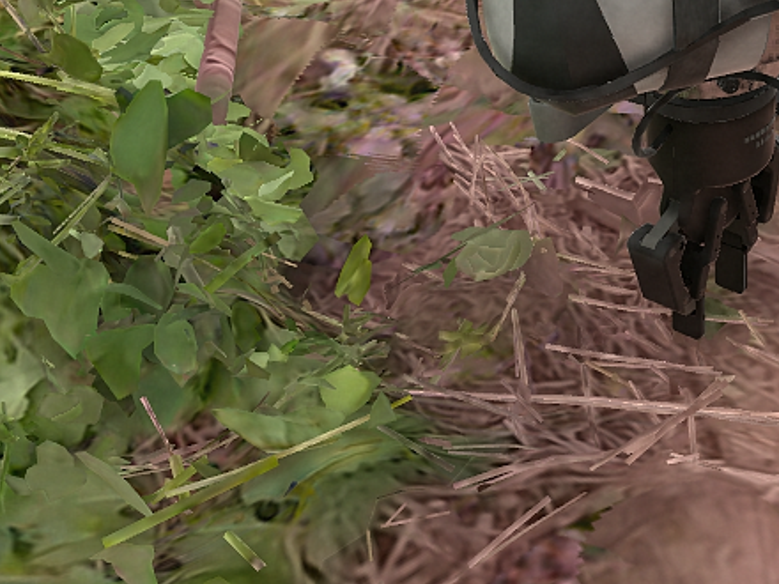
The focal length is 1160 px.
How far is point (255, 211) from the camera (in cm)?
89.0
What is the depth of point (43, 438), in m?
0.736
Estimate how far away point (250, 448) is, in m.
0.728
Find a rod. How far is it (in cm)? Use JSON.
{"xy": [229, 11], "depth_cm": 108.0}
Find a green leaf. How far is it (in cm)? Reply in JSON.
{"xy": [493, 248], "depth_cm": 78.8}
